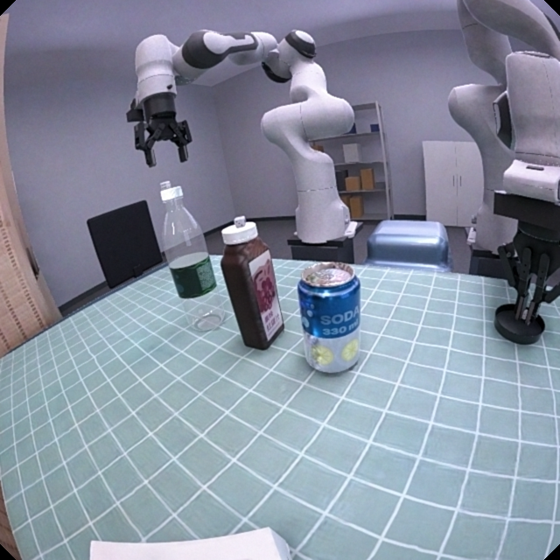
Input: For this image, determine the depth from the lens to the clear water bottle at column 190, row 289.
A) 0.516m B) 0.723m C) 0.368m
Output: C
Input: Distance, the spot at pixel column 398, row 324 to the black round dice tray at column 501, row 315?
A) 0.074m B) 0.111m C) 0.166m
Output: C
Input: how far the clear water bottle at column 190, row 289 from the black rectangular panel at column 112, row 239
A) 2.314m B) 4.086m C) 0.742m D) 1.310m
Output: D
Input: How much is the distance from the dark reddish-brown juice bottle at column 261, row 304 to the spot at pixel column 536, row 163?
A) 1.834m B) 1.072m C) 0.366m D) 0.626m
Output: C
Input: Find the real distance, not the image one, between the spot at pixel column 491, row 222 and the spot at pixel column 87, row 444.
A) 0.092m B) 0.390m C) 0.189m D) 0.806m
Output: D
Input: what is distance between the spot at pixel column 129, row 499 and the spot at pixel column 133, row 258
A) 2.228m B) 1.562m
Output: B
